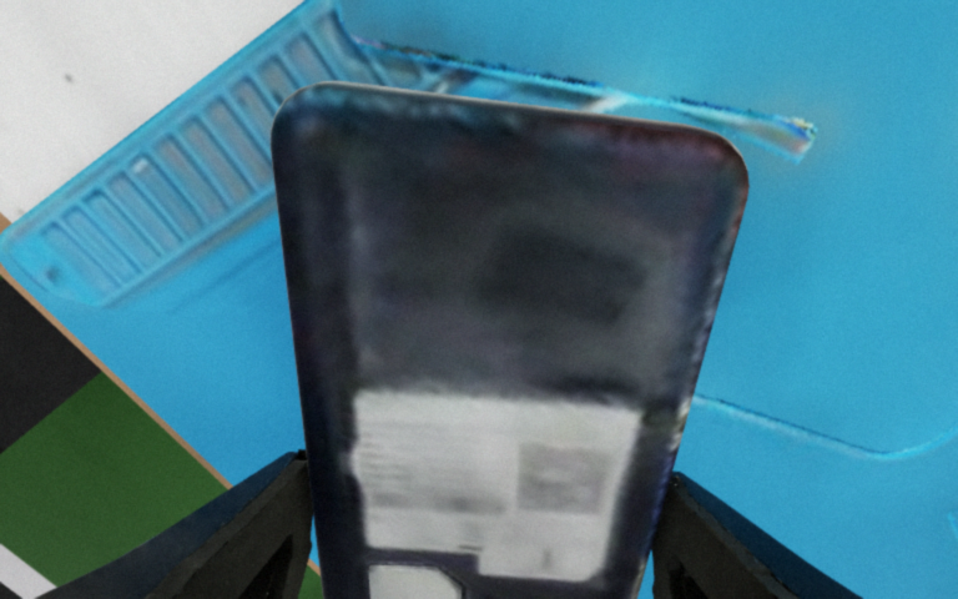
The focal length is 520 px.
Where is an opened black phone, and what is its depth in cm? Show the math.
Pixel: (560, 256)
Edge pixels: (293, 340), (708, 340)
Size in the image = 708 - 293 = 415 px
Real size ≈ 5.9 cm
Distance = focal length · real size / size in the image = 520 · 5.9 / 415 = 7.4 cm
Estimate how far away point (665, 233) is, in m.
0.066
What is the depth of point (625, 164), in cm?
6.3
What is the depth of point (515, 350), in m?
0.075
